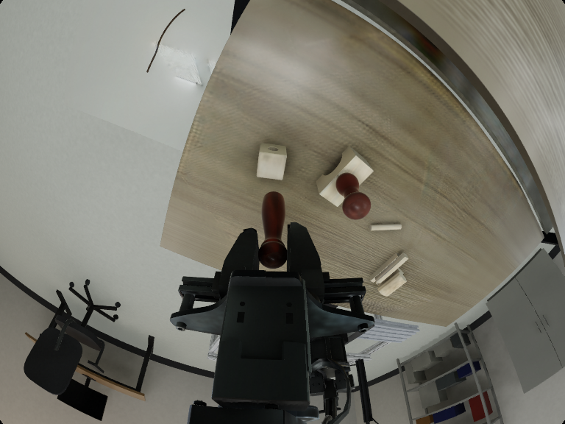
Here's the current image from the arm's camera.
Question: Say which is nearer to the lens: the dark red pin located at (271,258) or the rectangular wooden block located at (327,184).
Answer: The dark red pin, I think.

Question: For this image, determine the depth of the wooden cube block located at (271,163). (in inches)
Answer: Close to 9.7 in.

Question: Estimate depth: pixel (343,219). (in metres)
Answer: About 0.326 m from the camera.

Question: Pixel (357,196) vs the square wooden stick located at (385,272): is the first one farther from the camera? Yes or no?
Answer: no

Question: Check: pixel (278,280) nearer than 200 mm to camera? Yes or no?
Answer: yes

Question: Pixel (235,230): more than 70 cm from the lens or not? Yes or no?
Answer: no

